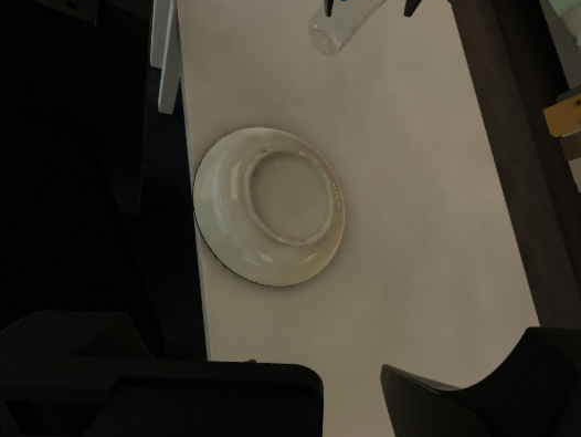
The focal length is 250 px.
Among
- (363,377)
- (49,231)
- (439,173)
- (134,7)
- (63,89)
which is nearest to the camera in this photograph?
(134,7)

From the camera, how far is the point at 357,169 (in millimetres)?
370

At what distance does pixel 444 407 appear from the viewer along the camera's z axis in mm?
71

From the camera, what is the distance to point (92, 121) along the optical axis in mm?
401

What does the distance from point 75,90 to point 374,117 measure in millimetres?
411

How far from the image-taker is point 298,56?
0.363 meters

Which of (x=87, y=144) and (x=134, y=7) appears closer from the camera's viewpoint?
(x=134, y=7)

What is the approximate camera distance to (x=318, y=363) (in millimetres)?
271

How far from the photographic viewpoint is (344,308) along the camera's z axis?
0.303m

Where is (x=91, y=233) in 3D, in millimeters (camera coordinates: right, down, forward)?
(-264, 23, 382)

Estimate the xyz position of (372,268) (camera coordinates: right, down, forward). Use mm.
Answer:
(121, 71, 341)

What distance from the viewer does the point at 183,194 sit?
0.989 meters

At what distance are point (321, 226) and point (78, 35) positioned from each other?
0.974 ft

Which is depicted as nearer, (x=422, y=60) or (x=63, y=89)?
(x=63, y=89)

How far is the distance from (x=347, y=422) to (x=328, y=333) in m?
0.096

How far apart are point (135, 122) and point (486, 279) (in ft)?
2.315

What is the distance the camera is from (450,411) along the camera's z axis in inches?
2.69

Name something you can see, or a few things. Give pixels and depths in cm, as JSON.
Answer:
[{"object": "white plate", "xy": [276, 176], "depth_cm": 26.3}]
